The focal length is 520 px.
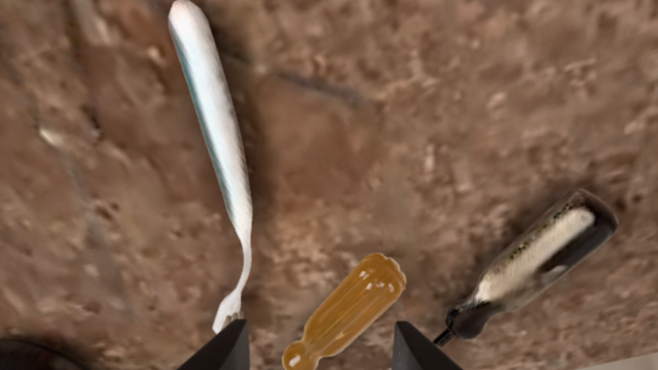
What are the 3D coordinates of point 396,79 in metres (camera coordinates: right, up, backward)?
(0.019, 0.029, -0.144)

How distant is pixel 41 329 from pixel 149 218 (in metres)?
0.076

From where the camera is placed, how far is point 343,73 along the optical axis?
0.470 feet

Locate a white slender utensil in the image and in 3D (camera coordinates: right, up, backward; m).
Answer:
(209,100), at (-0.032, 0.023, -0.138)

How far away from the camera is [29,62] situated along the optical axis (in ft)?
0.459

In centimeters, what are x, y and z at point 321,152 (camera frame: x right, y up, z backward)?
(-0.2, 1.0, -15.7)

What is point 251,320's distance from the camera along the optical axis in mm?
200

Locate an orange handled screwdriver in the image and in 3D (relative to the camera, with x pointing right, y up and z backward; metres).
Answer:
(348, 323), at (0.006, -0.046, -0.174)

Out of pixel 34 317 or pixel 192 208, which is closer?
pixel 192 208

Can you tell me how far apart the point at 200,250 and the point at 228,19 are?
0.267ft

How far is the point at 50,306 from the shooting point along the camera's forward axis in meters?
0.194

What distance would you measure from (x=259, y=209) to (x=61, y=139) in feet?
0.207

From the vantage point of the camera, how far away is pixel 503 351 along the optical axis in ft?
0.698

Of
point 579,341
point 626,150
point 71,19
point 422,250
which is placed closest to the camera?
point 71,19

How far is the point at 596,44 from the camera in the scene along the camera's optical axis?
0.458ft

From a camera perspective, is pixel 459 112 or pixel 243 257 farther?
pixel 243 257

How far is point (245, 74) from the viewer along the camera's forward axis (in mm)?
143

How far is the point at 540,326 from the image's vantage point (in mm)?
204

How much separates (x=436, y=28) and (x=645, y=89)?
6.3 centimetres
